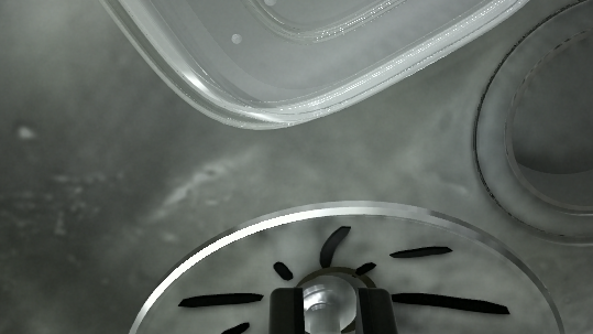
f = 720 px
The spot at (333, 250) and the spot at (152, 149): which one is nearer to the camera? the spot at (333, 250)
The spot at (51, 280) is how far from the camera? roughly 30.5 cm
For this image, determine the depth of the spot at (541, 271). roughly 33.2 cm
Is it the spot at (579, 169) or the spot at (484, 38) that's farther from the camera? the spot at (579, 169)
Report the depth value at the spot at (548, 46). roughly 28.3 cm
